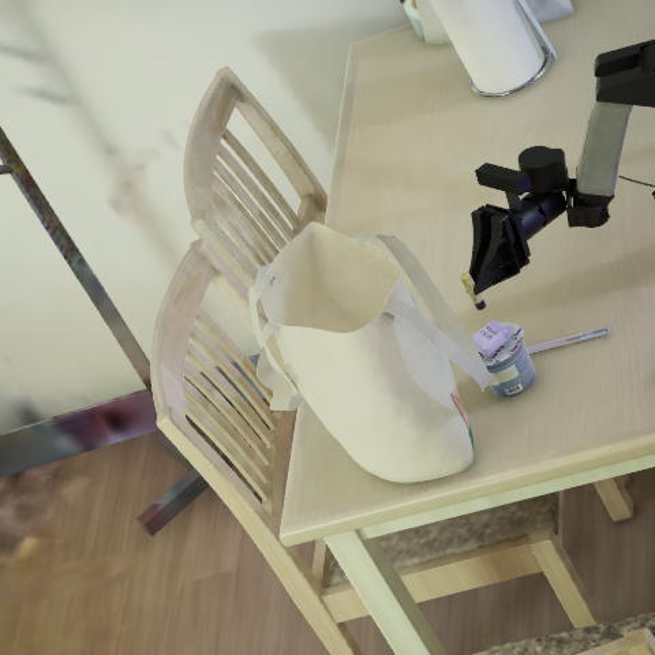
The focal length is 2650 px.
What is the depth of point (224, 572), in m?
5.31
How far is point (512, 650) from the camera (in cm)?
418.7
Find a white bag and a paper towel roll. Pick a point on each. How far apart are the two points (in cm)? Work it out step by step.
White bag: at (321, 337), depth ≈ 383.3 cm
Paper towel roll: at (494, 53), depth ≈ 463.5 cm
Gap in the image plane ≈ 59.5 cm
Depth gap = 463.5 − 383.3 = 80.2 cm
Total distance = √(gap in the image plane² + depth gap²) = √(59.5² + 80.2²) = 99.9 cm
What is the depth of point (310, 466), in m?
4.17
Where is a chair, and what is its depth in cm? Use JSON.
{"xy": [210, 108], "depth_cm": 493.1}
